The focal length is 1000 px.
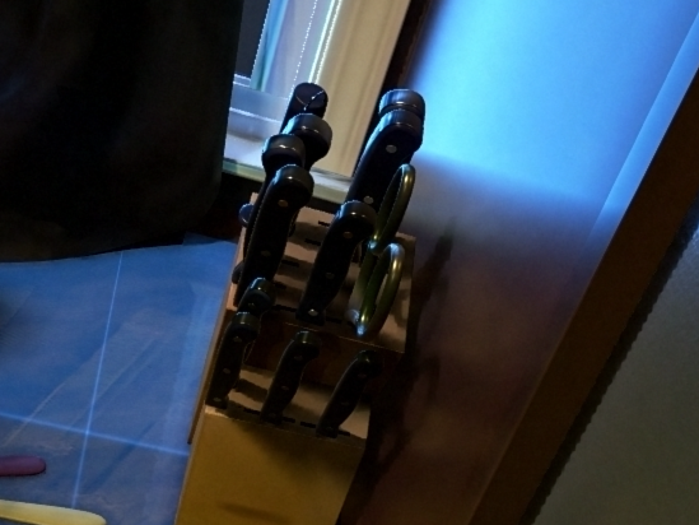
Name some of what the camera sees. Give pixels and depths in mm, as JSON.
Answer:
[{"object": "kitchen shears", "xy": [395, 256], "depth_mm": 494}, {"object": "knife", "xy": [352, 391], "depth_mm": 566}]

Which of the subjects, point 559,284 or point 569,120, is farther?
point 569,120

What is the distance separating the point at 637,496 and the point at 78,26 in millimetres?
694

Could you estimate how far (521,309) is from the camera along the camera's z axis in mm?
442

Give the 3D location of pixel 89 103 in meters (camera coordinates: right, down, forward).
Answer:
(-0.231, -0.140, 0.908)

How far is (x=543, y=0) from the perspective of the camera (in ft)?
1.783

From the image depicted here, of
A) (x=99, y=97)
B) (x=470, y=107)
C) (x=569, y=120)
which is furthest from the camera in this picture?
(x=99, y=97)

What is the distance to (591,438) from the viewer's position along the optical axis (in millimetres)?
396

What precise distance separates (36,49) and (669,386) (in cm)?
70.3

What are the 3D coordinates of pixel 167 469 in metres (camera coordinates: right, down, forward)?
(-0.132, 0.150, 0.719)

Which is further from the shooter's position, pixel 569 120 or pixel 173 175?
pixel 173 175

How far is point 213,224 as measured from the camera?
1.027m

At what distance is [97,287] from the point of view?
0.881m

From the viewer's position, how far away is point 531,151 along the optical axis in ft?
1.609

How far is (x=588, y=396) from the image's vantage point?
41.0cm

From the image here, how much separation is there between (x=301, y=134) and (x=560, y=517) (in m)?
0.229

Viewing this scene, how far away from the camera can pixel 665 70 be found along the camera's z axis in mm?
354

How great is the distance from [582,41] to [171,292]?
0.538 meters
